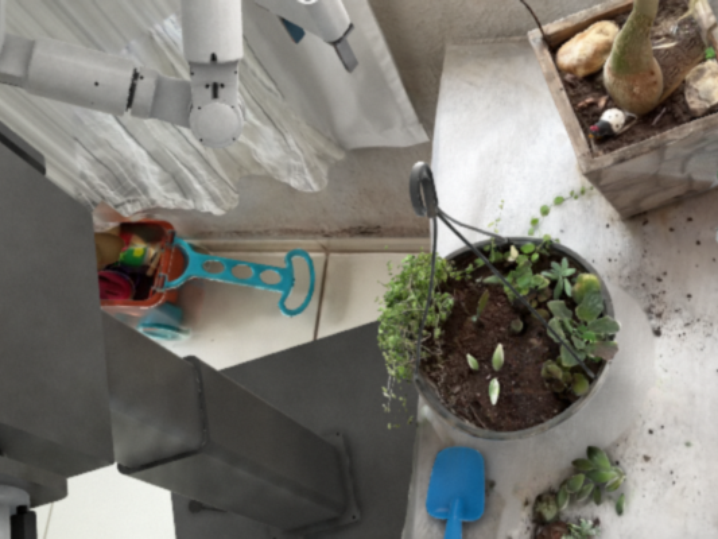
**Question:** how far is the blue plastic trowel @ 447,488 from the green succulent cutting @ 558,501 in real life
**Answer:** 14cm

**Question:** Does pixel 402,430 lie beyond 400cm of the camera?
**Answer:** no

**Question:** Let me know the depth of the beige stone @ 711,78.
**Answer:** 108cm

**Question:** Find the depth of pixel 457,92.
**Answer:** 145cm

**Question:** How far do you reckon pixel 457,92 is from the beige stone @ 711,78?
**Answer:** 44cm

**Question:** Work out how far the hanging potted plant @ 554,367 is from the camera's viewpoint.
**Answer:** 112cm

